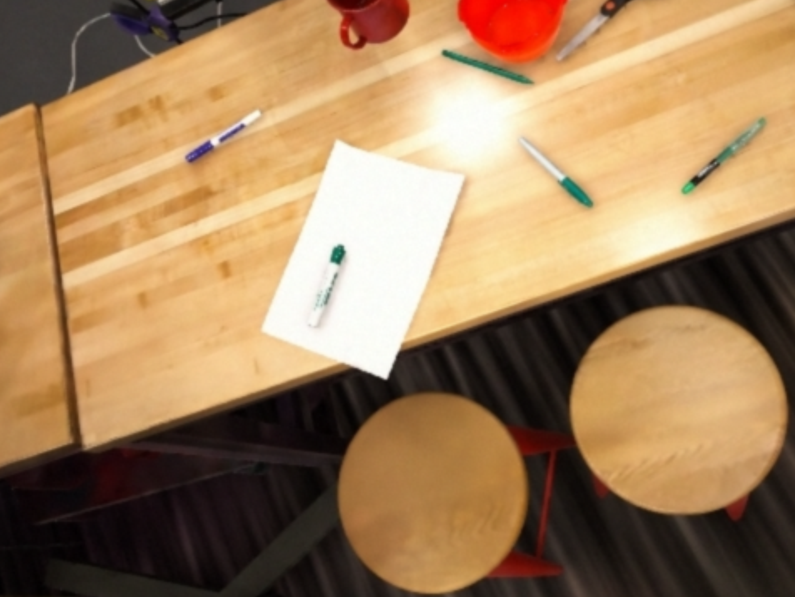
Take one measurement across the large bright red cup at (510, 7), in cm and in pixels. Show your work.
Real size ≈ 14.2 cm
Edge pixels: (457, 7), (564, 7)
Apparent size = 564 - 457 = 107 px
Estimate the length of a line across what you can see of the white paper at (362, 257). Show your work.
Real size ≈ 29.3 cm
Edge pixels: (324, 355), (401, 160)
Apparent size = sqrt((401 - 324)^2 + (355 - 160)^2) = 210 px
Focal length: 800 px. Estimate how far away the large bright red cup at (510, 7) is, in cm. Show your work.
Depth = focal length * real size / apparent size = 800 * 14.2 / 107 = 106.2 cm
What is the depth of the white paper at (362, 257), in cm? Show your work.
Depth = focal length * real size / apparent size = 800 * 29.3 / 210 = 111.6 cm
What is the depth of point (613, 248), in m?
1.011
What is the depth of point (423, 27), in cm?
116.3
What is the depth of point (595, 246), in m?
1.019
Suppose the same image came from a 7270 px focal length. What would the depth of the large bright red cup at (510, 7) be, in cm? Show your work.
Depth = focal length * real size / apparent size = 7270 * 14.2 / 107 = 964.8 cm
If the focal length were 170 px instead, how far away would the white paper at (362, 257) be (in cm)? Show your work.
Depth = focal length * real size / apparent size = 170 * 29.3 / 210 = 23.7 cm
